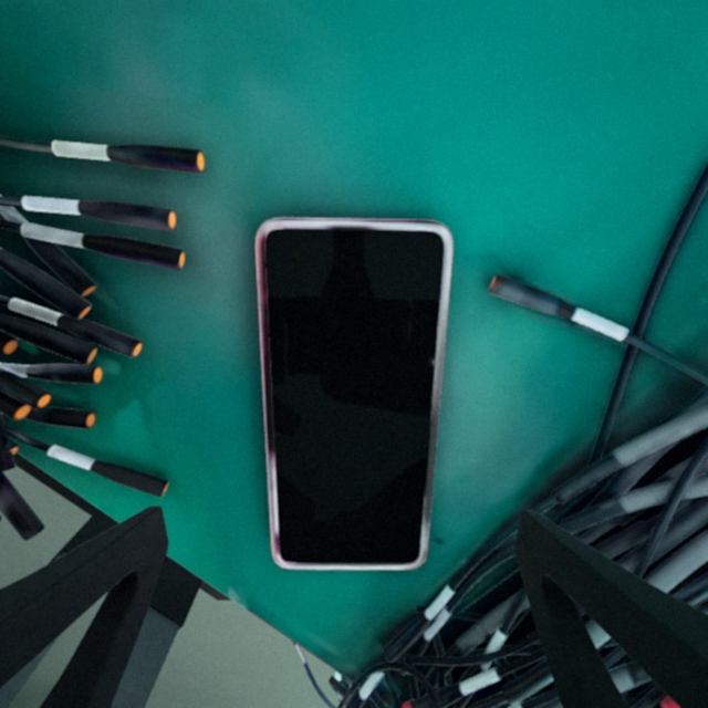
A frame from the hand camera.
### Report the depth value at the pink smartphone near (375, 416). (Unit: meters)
About 0.171 m

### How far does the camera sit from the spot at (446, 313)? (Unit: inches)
About 6.2 in

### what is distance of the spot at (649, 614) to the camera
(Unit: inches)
About 2.4 in

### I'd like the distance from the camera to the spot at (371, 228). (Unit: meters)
About 0.148 m

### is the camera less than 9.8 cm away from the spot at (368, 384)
No

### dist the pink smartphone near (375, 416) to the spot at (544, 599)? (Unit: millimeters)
About 93 mm

